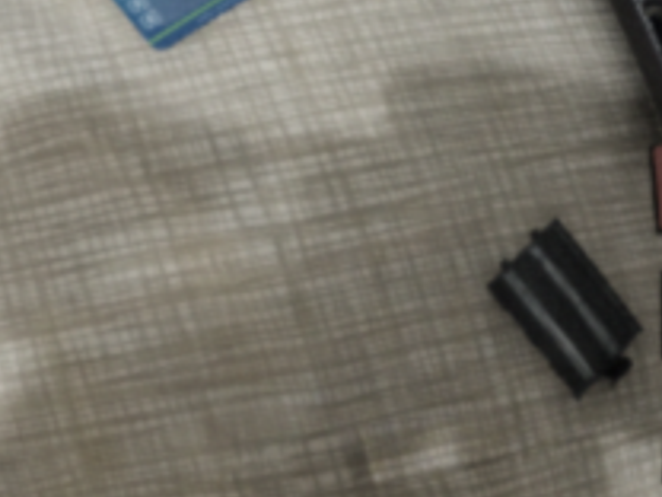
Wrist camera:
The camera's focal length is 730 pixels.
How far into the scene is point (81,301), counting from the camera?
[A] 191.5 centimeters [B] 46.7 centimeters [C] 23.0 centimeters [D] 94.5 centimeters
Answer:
[C] 23.0 centimeters
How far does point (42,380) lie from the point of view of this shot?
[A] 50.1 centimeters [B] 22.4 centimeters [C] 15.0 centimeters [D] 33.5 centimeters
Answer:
[B] 22.4 centimeters
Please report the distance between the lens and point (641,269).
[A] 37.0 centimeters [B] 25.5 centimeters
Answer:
[B] 25.5 centimeters
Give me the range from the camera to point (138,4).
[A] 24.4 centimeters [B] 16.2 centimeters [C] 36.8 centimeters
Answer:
[A] 24.4 centimeters
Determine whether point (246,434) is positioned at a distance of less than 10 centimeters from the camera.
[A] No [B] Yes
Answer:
[A] No
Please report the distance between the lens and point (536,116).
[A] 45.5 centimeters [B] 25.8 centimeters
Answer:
[B] 25.8 centimeters
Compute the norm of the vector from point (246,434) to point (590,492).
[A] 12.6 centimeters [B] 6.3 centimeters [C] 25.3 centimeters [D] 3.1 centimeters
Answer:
[A] 12.6 centimeters
